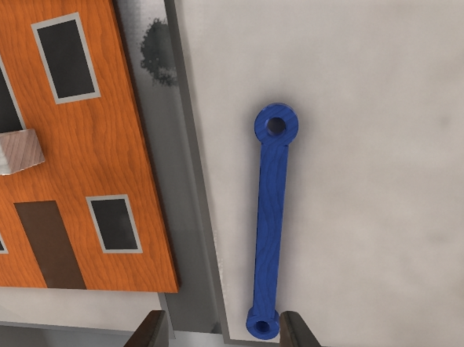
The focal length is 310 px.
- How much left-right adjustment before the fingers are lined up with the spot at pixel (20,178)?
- 14.3 centimetres to the left.
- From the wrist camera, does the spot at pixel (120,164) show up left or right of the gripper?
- Left.
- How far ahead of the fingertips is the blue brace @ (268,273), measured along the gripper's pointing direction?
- 7.5 centimetres.
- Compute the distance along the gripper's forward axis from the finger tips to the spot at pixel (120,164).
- 10.7 centimetres.
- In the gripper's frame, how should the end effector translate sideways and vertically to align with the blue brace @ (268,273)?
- 2.7 centimetres to the right; 5.1 centimetres down.
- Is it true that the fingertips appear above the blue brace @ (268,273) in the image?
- No.
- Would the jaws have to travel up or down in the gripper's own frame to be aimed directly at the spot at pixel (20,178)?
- Down.
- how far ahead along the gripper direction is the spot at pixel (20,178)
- 12.2 centimetres.
